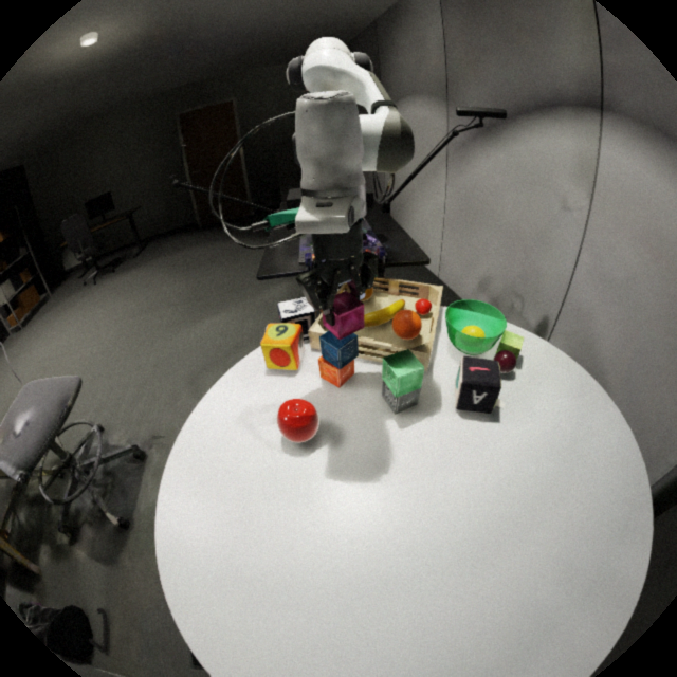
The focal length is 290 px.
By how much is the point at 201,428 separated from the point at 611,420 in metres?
0.900

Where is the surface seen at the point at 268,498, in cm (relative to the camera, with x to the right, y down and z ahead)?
(-11.5, 26.3, 42.1)

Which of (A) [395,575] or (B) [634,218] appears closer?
(A) [395,575]

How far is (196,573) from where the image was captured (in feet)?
1.017

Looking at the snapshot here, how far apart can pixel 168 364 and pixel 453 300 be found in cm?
215.2

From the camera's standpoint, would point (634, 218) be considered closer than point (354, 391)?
No

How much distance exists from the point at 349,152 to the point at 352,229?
10.4 cm

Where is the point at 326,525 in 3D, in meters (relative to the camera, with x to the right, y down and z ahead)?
(-0.019, 0.284, 0.383)

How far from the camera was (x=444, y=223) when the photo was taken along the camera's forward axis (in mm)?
2095

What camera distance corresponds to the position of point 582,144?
29.83 inches

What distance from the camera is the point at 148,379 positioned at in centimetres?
169.4

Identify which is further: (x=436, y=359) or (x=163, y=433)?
(x=163, y=433)

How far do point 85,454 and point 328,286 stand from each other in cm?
164.2

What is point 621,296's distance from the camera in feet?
2.699

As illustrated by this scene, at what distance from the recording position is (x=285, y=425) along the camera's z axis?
18.23 inches

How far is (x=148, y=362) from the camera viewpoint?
6.004 feet

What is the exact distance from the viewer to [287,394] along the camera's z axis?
0.600 m
